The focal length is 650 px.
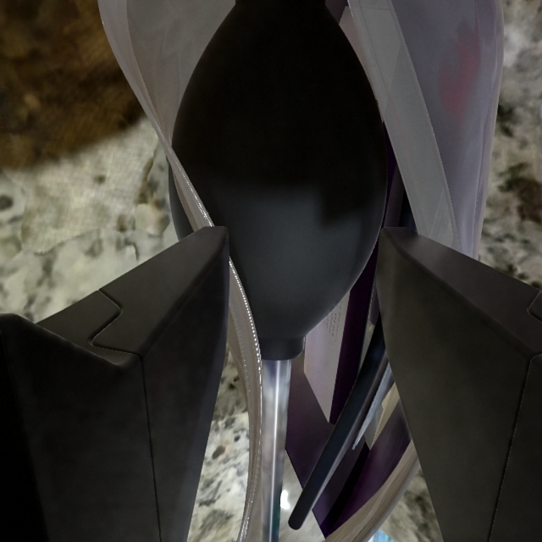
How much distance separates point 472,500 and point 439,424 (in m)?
0.011

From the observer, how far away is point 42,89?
152mm

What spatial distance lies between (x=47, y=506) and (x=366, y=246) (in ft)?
0.391

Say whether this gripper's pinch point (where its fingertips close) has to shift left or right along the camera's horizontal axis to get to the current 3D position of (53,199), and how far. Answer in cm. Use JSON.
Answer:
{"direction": "left", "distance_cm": 6.0}

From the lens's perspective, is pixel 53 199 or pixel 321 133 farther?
pixel 53 199

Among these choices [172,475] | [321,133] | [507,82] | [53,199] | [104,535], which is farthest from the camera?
[507,82]

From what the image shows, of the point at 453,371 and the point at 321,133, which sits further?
the point at 321,133

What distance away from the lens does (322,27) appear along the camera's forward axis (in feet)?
0.477

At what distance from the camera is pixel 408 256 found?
8.9 cm

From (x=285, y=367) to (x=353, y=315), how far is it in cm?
3.3

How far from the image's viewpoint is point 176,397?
0.233 feet

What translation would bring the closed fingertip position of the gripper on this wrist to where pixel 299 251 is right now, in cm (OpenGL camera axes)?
(0.1, 0.2, -3.2)

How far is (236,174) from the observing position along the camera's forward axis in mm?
138

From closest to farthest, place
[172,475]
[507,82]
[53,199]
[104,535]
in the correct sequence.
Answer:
[104,535]
[172,475]
[53,199]
[507,82]

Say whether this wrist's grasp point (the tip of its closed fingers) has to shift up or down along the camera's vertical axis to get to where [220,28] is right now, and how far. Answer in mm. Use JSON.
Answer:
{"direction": "up", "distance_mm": 54}

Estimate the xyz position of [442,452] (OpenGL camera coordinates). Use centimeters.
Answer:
(2.1, -2.2, -8.0)

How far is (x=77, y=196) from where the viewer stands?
0.550 ft

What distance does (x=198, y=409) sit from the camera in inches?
3.26

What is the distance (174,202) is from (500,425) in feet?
0.342

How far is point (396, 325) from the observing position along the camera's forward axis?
95mm

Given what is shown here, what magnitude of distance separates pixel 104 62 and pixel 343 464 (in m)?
0.158

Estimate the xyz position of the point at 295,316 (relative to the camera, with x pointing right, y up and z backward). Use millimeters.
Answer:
(6, -11, -153)

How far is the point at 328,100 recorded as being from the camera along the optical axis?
5.48 inches

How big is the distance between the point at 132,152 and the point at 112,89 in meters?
0.017

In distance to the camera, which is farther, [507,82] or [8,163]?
[507,82]

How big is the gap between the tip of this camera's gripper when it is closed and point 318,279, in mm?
38

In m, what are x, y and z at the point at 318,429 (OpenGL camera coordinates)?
(0.017, -0.056, -0.231)
